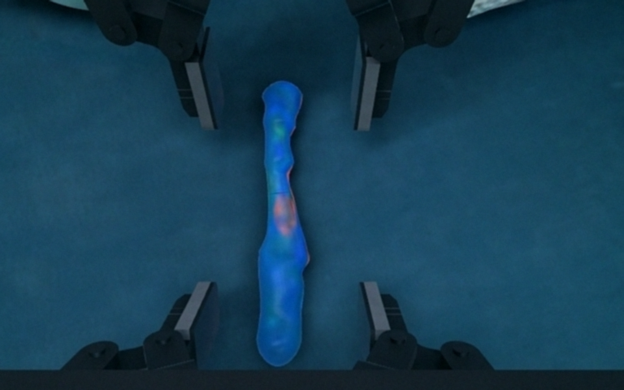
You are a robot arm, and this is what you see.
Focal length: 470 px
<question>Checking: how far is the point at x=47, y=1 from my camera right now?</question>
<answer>Somewhere near 24.2 cm.</answer>
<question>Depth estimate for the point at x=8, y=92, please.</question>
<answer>The camera is 23.3 cm from the point at x=8, y=92.</answer>
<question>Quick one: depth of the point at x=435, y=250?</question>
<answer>The depth is 22.1 cm.</answer>
